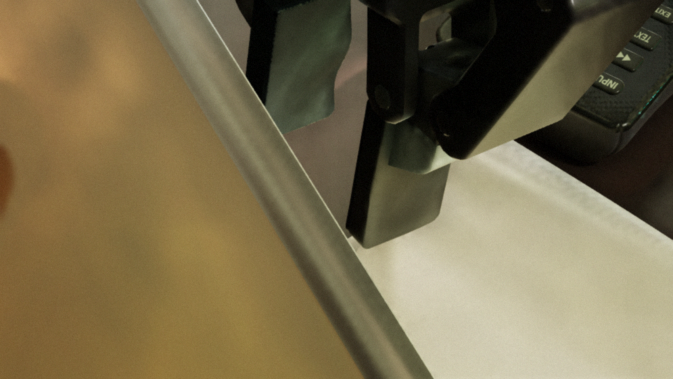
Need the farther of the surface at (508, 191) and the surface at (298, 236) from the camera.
surface at (508, 191)
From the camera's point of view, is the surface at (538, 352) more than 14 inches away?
Yes.
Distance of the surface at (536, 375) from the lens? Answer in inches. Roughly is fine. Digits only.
22
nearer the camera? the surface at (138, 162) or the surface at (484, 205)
surface at (138, 162)
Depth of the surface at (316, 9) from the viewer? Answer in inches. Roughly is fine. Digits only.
22
